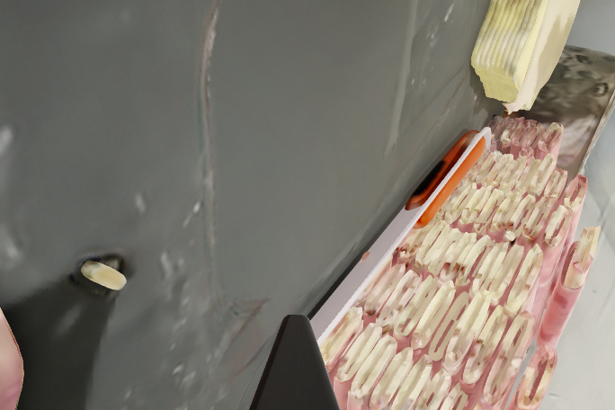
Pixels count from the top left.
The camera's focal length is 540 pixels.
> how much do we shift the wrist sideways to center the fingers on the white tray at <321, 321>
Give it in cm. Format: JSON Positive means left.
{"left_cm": -1.4}
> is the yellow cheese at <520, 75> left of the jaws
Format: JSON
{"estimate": false}
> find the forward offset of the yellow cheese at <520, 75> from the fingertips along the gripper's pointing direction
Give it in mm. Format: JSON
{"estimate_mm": 353}
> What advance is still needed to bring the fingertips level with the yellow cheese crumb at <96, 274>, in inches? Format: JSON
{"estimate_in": 2.1}
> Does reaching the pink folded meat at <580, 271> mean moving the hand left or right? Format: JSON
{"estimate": "right"}
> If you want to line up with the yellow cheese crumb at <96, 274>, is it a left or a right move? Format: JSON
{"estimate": "left"}
